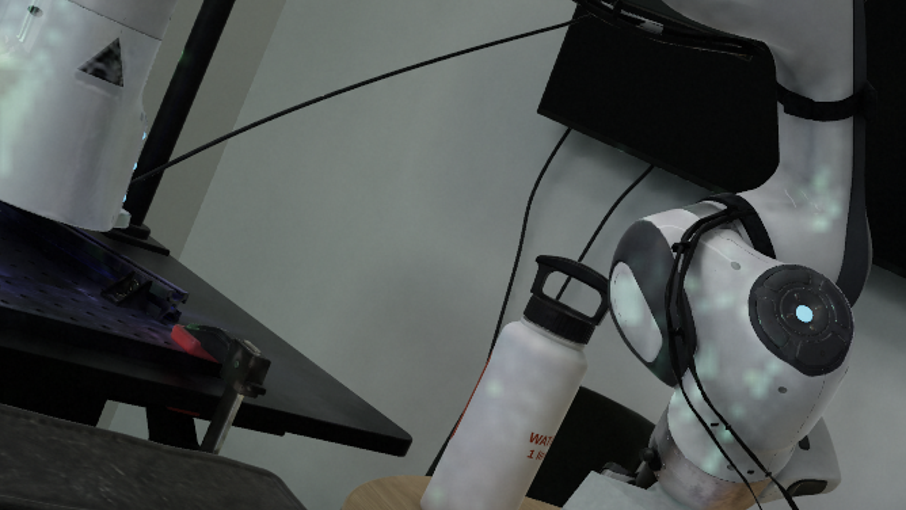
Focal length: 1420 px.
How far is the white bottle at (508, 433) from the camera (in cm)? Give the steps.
Physical size ≈ 8.9 cm
Endpoints: (464, 411), (546, 452)
Size in pixels = √((546 − 464)² + (452 − 411)²) = 92 px
Depth = focal length × physical size / size in pixels = 1420 × 8.9 / 92 = 137.4 cm
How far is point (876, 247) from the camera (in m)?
1.924
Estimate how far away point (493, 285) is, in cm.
250.9
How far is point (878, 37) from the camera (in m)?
1.939
